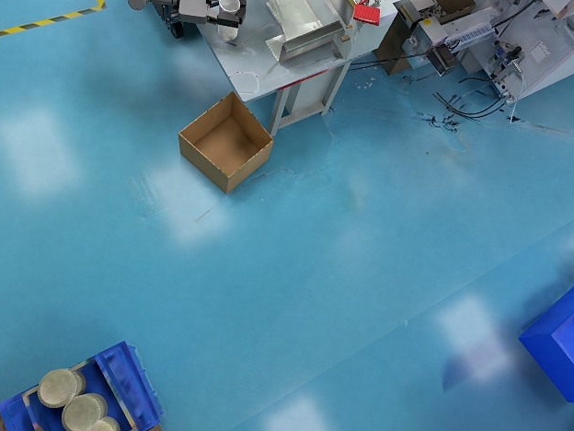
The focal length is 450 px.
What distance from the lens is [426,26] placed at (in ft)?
7.431

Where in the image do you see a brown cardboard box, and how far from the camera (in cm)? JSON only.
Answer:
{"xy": [229, 130], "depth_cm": 253.2}

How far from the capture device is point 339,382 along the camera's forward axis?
2225 millimetres

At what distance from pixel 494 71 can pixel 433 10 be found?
19.94 inches

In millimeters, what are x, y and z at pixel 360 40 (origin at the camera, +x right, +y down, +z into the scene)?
(323, -774, 2001)

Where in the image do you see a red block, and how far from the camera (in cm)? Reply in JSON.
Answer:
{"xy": [364, 14], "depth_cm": 187.4}

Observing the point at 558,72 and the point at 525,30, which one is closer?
the point at 525,30

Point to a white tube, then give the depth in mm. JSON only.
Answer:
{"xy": [232, 3], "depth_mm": 1940}

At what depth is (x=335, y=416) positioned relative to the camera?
7.133 feet

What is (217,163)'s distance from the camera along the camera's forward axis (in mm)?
2459

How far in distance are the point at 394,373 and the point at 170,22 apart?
2.164 m

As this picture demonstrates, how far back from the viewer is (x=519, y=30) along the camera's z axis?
248.2 centimetres

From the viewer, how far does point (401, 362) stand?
90.83 inches

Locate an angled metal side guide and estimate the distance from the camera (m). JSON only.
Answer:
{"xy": [323, 35], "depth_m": 1.978}

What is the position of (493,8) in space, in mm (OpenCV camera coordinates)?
(1159, -1159, 2546)

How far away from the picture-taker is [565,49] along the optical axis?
230.2 centimetres

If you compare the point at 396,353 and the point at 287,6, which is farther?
the point at 396,353

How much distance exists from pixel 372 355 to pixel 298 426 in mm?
496

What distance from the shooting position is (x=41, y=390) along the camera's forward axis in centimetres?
161.1

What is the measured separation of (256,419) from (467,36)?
2264 mm

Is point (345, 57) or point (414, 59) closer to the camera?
point (345, 57)
